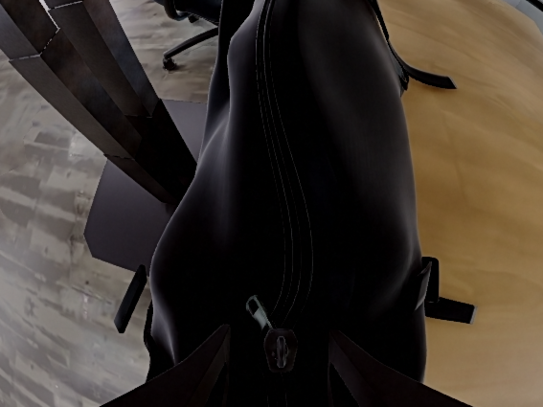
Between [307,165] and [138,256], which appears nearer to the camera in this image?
[307,165]

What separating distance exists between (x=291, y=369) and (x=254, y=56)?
0.141 m

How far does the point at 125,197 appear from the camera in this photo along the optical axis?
813 mm

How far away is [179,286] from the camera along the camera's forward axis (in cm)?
12.8

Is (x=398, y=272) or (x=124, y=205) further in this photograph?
(x=124, y=205)

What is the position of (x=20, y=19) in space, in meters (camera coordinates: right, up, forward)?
(-0.252, 0.180, 0.149)

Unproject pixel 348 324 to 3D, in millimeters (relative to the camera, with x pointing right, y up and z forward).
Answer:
(28, -44, 91)

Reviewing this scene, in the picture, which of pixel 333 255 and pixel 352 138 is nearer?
pixel 333 255

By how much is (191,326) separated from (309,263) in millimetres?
55

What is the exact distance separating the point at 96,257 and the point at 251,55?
87.5 centimetres

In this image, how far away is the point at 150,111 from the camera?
489 millimetres

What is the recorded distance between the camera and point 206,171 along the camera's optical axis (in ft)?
0.611

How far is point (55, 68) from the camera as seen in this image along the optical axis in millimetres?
225

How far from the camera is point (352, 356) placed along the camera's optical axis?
0.067 meters

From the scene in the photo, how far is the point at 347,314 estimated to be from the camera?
0.300 feet

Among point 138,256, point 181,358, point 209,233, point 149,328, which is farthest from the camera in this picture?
point 138,256

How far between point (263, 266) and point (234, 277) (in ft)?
0.054

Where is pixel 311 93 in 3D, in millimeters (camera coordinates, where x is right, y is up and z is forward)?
(19, 51, 121)

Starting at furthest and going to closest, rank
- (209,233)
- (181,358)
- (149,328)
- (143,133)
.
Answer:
(143,133) > (149,328) > (209,233) > (181,358)

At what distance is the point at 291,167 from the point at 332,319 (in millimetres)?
62

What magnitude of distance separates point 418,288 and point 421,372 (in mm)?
41

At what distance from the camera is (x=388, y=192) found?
5.57 inches

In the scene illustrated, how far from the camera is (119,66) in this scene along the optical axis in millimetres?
349
